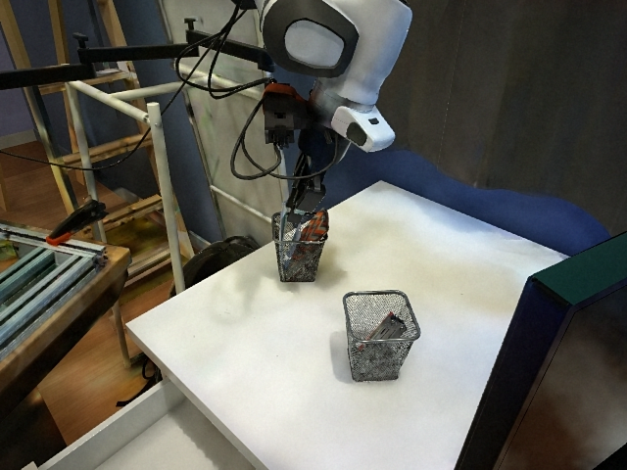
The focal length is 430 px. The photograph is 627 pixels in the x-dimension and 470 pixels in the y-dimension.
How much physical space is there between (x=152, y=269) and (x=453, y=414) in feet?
5.344

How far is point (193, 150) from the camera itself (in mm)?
1782

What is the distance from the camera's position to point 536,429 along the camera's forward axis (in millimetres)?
244

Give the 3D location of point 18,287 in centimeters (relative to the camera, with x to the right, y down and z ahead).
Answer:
(-48.4, 8.6, 70.7)

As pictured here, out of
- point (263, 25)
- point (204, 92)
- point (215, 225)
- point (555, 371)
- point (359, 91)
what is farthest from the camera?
point (215, 225)

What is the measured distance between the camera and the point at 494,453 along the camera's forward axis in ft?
0.769

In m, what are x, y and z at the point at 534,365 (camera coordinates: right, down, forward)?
(0.100, 0.059, 0.195)

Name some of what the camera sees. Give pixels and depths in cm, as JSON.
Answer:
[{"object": "mesh basket", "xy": [310, 274], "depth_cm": 80.8}]

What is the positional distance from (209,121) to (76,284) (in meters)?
0.652

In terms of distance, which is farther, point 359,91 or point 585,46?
point 585,46

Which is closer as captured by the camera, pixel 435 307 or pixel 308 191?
pixel 308 191

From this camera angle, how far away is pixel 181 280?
0.966 m

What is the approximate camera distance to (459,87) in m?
0.822

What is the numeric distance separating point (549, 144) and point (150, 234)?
189.5cm

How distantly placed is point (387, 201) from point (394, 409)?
59.3 cm

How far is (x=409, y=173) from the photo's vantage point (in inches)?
44.22

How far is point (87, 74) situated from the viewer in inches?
34.92

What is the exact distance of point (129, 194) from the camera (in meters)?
2.392
